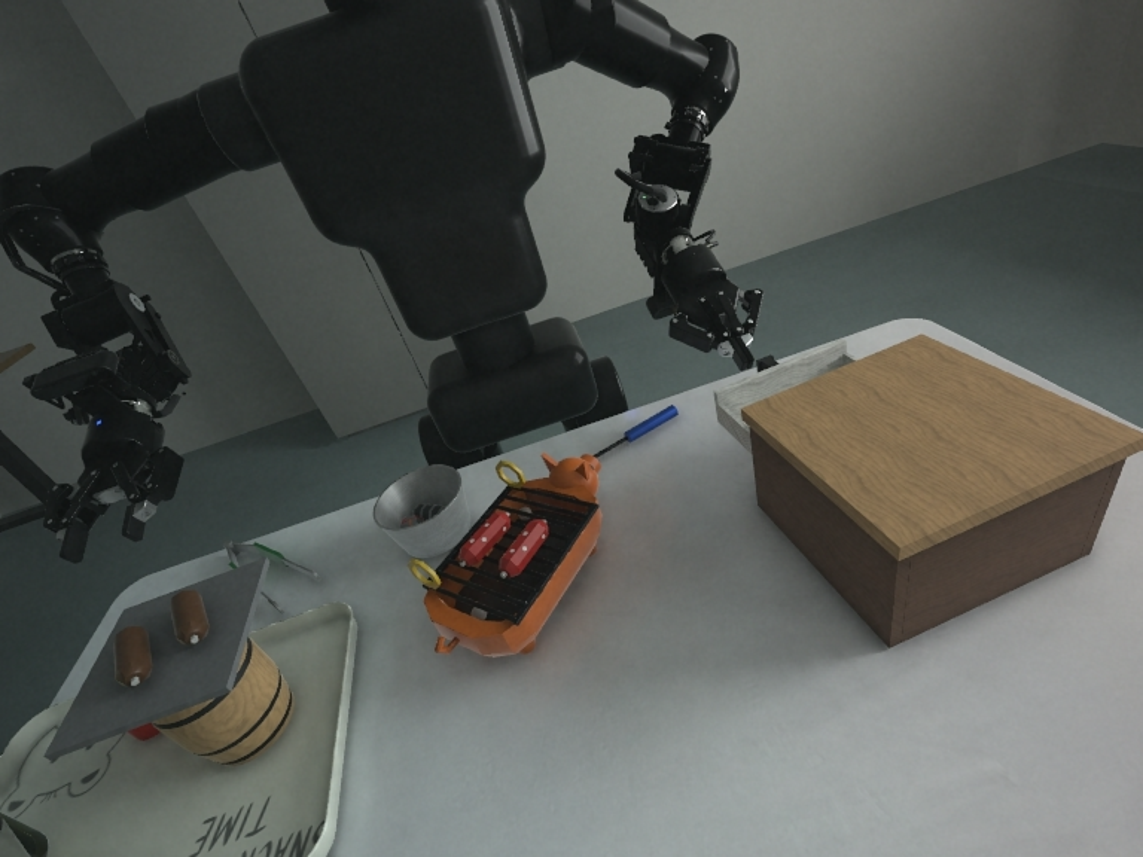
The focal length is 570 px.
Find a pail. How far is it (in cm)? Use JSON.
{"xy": [448, 481], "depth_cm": 72.3}
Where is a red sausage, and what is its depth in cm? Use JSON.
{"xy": [471, 551], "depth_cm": 54.3}
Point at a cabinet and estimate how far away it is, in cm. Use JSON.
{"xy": [966, 518], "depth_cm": 38.2}
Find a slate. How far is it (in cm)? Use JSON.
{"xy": [191, 665], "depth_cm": 45.3}
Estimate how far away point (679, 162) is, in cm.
79.7
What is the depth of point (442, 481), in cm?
72.8
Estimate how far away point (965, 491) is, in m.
0.398
